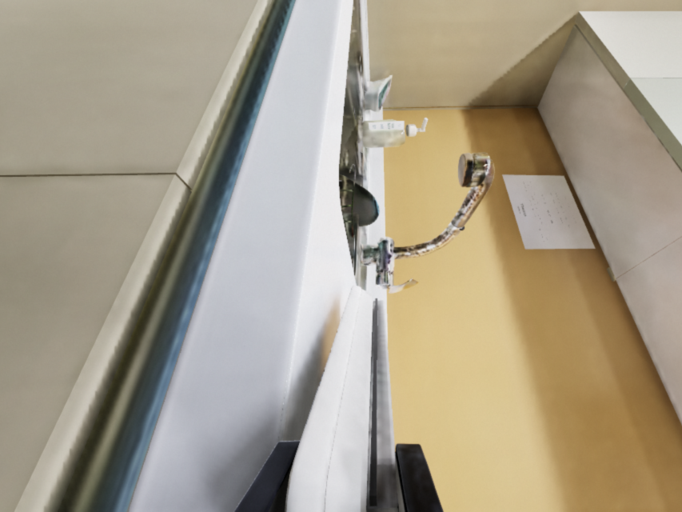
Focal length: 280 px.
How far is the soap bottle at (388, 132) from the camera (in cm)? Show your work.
True size ~ 12.5 cm
Opposite edges: (363, 134), (404, 132)
Size in the image = sqrt((404 - 363)**2 + (134 - 132)**2) = 41 px
Distance from the camera = focal length * true size / size in the image = 280 * 12.5 / 41 = 85.4 cm
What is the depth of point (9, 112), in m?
0.22
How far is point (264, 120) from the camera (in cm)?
18.5
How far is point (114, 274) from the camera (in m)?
0.15
